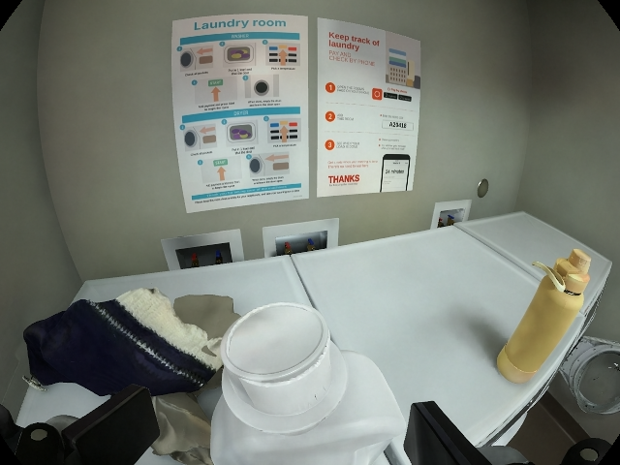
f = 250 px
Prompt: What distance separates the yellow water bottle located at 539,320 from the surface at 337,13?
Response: about 0.932 m

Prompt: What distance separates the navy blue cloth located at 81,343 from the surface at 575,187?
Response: about 1.949 m

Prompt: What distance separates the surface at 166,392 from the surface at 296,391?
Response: about 0.316 m

